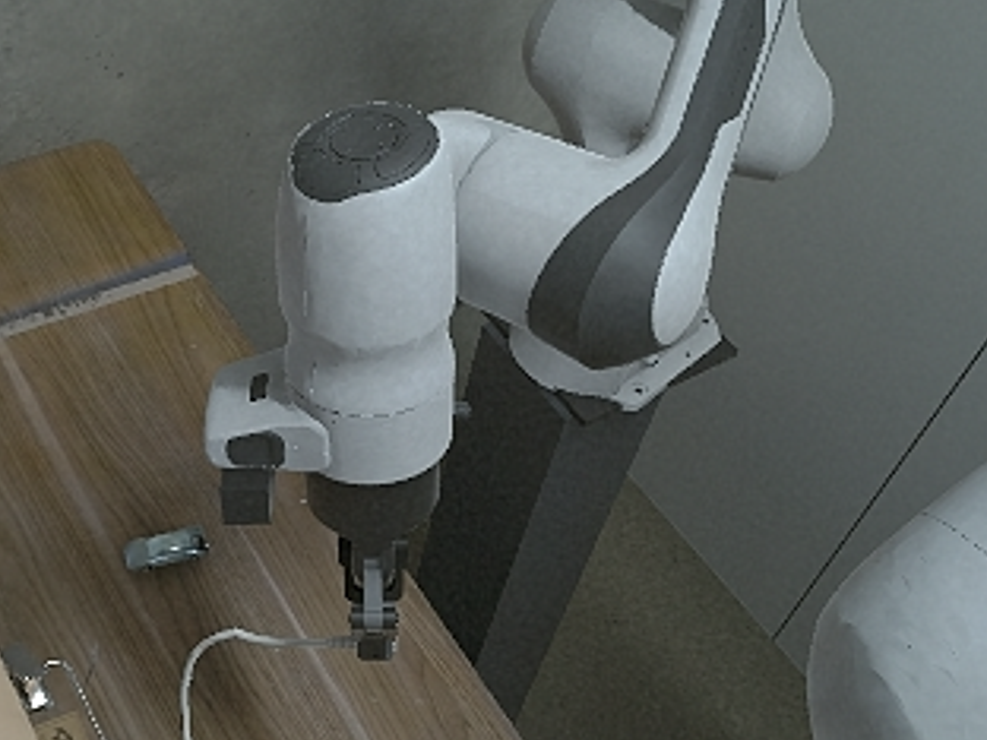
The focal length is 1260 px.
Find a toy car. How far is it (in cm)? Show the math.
Pixel: (162, 555)
Endpoints: (126, 559), (205, 541)
Size in the image = sqrt((205 - 126)^2 + (559 - 541)^2) = 81 px
Actual size ≈ 6.7 cm
Depth = focal length * actual size / size in the image = 1260 * 6.7 / 81 = 104.2 cm
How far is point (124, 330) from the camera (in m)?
1.242
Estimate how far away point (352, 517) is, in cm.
66.6
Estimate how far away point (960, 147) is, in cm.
145.8
